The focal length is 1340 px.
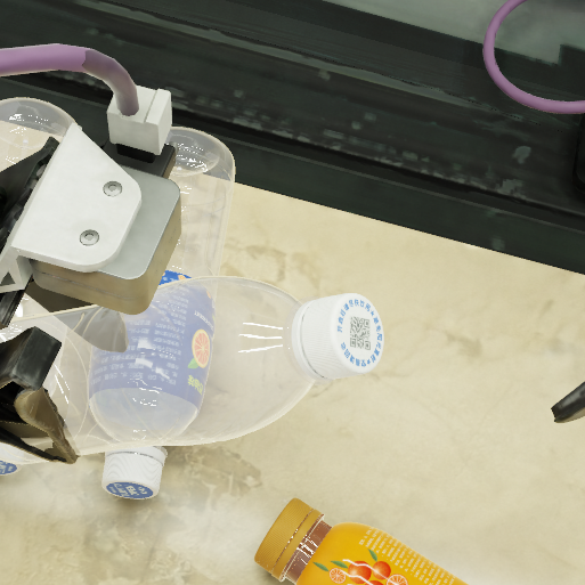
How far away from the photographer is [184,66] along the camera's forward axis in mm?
852

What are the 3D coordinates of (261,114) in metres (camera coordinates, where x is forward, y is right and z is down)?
(0.844, -0.019, -0.112)

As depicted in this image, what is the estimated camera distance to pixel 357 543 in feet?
2.19

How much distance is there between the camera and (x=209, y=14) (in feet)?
2.86

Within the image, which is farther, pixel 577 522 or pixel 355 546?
pixel 577 522

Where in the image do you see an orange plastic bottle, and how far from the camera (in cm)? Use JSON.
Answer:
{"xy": [357, 581], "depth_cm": 65.8}

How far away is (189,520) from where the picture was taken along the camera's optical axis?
0.72 metres

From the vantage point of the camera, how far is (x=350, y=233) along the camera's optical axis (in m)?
0.82

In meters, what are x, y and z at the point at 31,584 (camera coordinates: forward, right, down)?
(0.696, -0.135, 0.151)

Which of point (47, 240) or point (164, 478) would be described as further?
point (164, 478)

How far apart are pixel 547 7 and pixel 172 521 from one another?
17.40 inches

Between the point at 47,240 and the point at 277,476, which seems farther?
the point at 277,476

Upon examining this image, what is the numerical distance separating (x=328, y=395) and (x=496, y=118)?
0.750 feet

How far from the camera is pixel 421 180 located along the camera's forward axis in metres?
0.85

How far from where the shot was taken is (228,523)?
0.72m

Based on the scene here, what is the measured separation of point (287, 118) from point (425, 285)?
14.0cm

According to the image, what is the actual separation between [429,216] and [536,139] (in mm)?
89

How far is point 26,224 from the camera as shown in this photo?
427 millimetres
